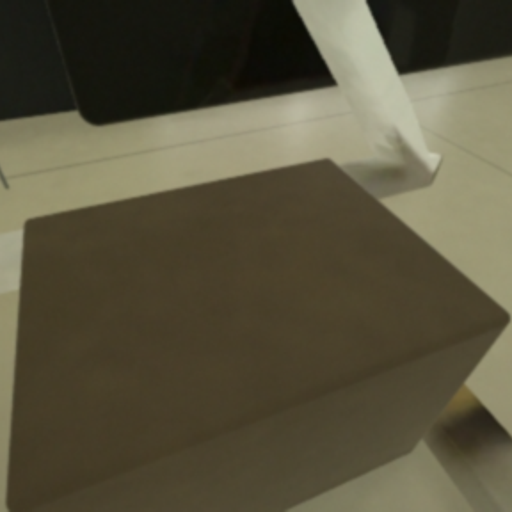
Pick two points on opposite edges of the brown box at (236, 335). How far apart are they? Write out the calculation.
Real size ≈ 19.1 cm
Edge pixels: (16, 335), (499, 335)
Size in the image = 499 − 16 = 483 px
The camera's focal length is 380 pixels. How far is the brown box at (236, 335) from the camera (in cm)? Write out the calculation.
Depth = focal length × real size ÷ size in the image = 380 × 19.1 ÷ 483 = 15.0 cm
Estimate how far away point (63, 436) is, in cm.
11.9
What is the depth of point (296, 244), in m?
0.186
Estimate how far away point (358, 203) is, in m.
0.212
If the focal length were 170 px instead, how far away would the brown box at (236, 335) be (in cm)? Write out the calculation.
Depth = focal length × real size ÷ size in the image = 170 × 19.1 ÷ 483 = 6.7 cm
